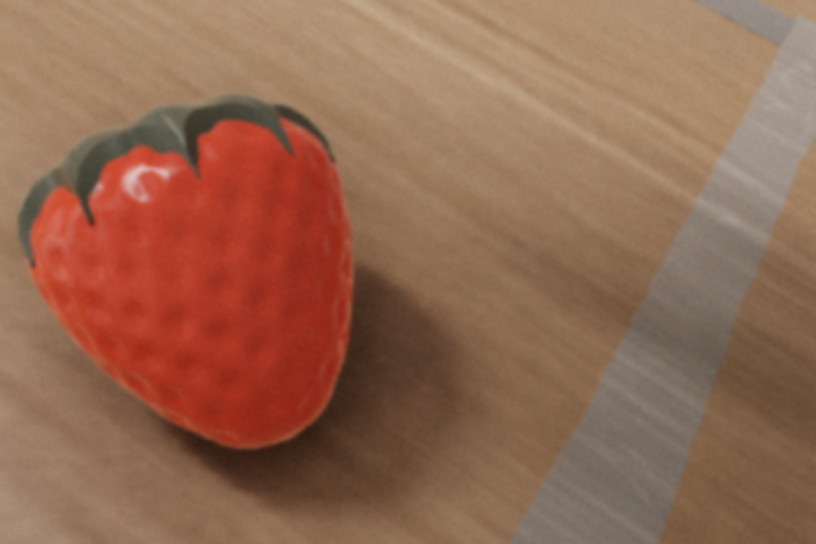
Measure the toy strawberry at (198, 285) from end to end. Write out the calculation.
Physical size ≈ 4.6 cm
Opposite edges: (154, 106), (239, 448)
Apparent size = √((239 - 154)² + (448 - 106)²) = 352 px
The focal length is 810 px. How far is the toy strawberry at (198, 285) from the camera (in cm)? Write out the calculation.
Depth = focal length × physical size / apparent size = 810 × 4.6 / 352 = 10.6 cm
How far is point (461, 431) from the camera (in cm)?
13.3
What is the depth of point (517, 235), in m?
0.165
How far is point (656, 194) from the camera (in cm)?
18.5
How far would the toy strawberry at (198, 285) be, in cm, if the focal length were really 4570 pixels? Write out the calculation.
Depth = focal length × physical size / apparent size = 4570 × 4.6 / 352 = 59.7 cm
